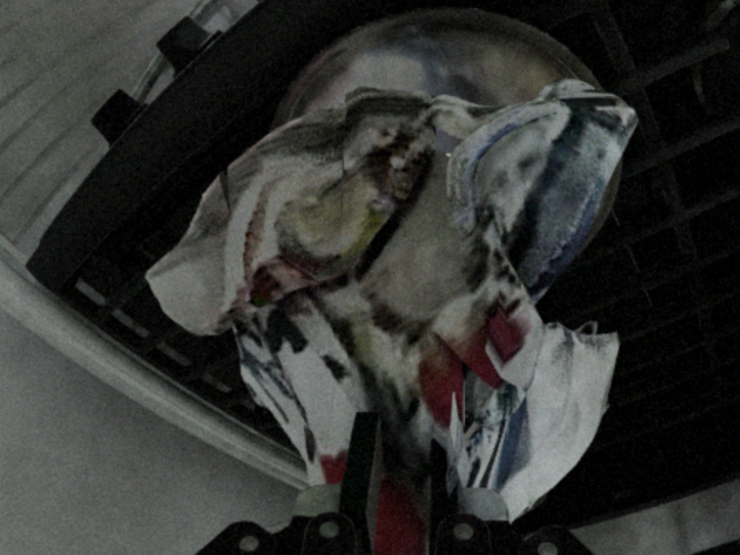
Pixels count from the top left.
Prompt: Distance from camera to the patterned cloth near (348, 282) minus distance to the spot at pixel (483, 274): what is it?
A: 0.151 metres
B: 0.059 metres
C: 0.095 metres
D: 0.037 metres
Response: D

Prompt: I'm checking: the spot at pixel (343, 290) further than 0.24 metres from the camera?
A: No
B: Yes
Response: A

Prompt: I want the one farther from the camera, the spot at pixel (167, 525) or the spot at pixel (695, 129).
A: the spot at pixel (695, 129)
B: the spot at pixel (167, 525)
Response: B

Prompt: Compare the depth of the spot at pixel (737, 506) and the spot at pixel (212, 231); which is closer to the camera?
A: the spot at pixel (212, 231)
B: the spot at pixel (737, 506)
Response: A

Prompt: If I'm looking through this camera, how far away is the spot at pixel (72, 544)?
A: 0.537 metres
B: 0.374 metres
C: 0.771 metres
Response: B

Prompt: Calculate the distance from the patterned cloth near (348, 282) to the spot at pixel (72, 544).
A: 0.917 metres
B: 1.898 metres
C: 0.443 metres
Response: C

